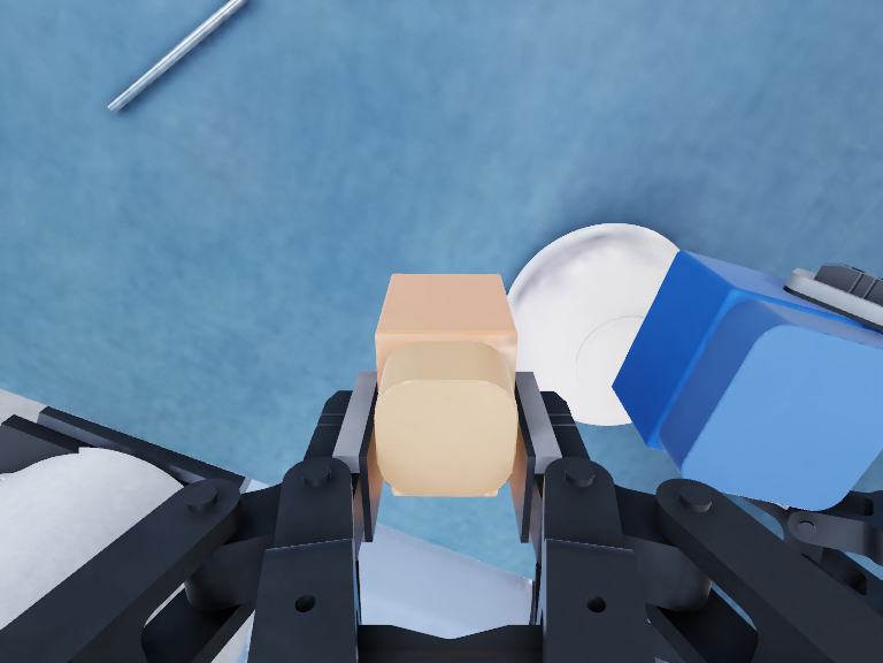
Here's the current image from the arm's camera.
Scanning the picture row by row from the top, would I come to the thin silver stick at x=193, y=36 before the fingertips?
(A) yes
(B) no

(A) yes

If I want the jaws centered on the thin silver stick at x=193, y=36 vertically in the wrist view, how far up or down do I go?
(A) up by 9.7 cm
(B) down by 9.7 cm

(A) up by 9.7 cm

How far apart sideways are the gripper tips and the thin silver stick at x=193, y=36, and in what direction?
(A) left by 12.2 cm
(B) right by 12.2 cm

(A) left by 12.2 cm

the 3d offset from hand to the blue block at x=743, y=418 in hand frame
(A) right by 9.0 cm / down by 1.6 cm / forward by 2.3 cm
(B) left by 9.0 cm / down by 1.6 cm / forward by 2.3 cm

(A) right by 9.0 cm / down by 1.6 cm / forward by 2.3 cm

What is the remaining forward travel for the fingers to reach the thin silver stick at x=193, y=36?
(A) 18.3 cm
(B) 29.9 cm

(A) 18.3 cm

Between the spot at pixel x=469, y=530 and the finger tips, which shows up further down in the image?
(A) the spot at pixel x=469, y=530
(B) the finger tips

(A) the spot at pixel x=469, y=530

